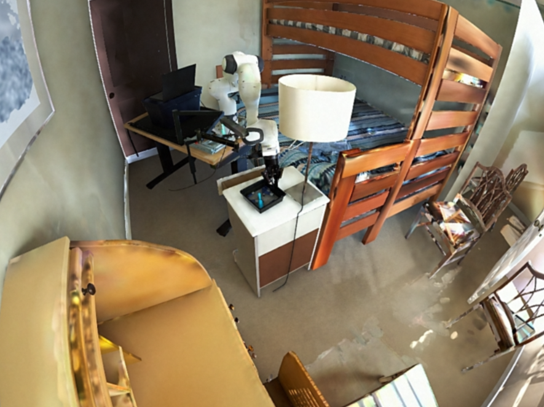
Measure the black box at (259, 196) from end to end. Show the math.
Physical span ~ 17.1 cm
Edge pixels: (248, 203), (277, 186)
Apparent span = sqrt((277 - 248)**2 + (203 - 186)**2) = 34 px
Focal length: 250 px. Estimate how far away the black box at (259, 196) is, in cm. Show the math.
Distance = focal length * physical span / apparent span = 250 * 17.1 / 34 = 125.7 cm
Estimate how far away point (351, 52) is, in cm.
138.6
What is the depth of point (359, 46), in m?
1.301
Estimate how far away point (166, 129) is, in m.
1.740
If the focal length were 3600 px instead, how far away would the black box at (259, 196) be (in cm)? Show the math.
Distance = focal length * physical span / apparent span = 3600 * 17.1 / 34 = 1810.6 cm
